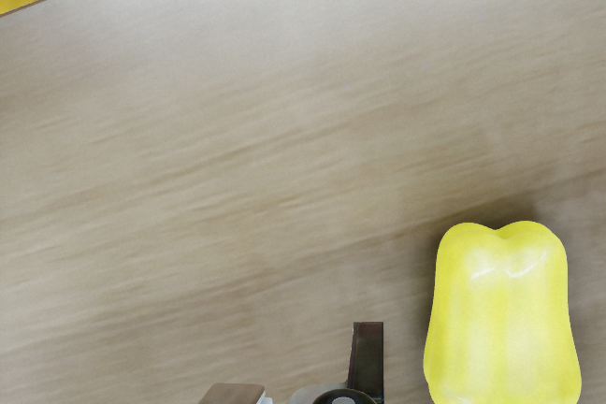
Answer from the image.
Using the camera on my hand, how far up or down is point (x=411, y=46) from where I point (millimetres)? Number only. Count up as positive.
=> +75
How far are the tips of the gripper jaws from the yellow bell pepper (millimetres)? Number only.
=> 17
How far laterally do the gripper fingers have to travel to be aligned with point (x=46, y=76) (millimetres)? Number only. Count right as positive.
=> -142
